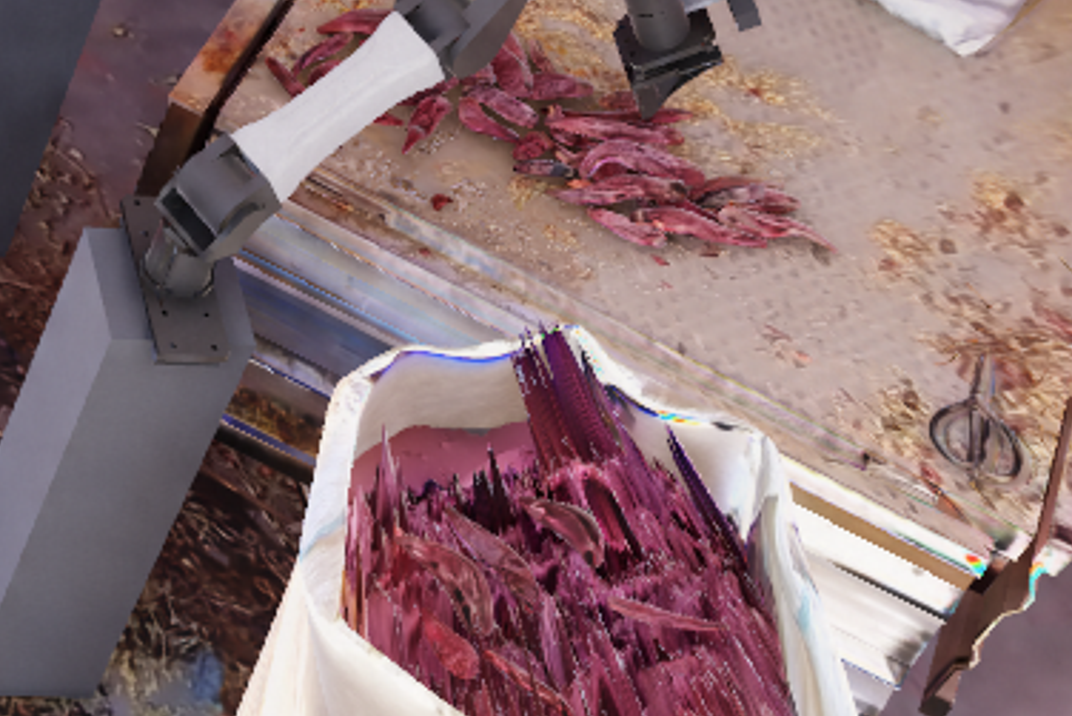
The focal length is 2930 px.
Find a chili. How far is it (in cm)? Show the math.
Position in the image: (677, 192)
Opposite edges: (545, 192), (686, 186)
Apparent size = sqrt((686 - 545)**2 + (192 - 186)**2) = 141 px
Physical size ~ 15.5 cm
Distance from the camera = focal length * physical size / apparent size = 2930 * 15.5 / 141 = 322.1 cm
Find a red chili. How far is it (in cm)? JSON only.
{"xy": [443, 634], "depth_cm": 259.6}
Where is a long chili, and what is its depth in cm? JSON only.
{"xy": [674, 138], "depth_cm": 319.5}
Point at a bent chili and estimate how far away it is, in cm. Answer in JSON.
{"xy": [668, 164], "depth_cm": 314.1}
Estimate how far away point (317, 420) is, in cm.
308.7
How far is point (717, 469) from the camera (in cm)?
275.2
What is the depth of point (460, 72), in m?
2.750
